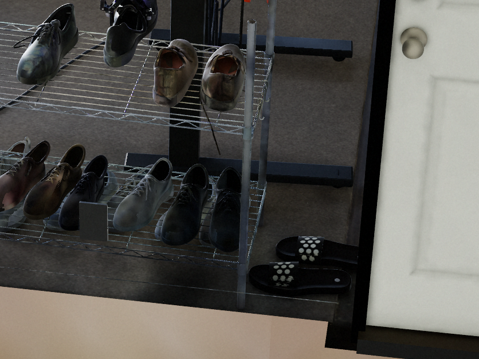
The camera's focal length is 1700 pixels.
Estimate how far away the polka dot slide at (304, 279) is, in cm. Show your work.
Real size ≈ 29.0 cm
Endpoints: (248, 279), (351, 279)
Size in the image = 351 - 248 = 103 px
Distance = focal length × real size / size in the image = 1700 × 29.0 / 103 = 478.6 cm
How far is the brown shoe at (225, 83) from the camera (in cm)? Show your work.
Real size ≈ 11.2 cm
Endpoints: (202, 78), (242, 88)
Size in the image = √((242 - 202)² + (88 - 78)²) = 41 px
Distance = focal length × real size / size in the image = 1700 × 11.2 / 41 = 464.4 cm
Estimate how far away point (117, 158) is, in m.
5.231
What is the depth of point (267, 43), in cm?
462.7
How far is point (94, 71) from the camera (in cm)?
566.8
